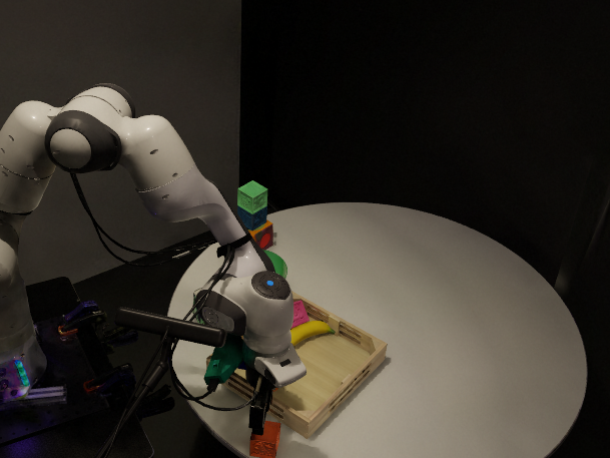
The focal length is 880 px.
The yellow banana at pixel (321, 329) lies at roughly 2.07m from the camera.
The orange block at pixel (266, 445) lies at roughly 1.78m from the camera.
The spot at pixel (449, 153) lies at roughly 2.68m from the camera.
The green block at pixel (253, 203) lies at roughly 2.22m from the camera.
The spot at pixel (256, 208) lies at roughly 2.24m from the camera.
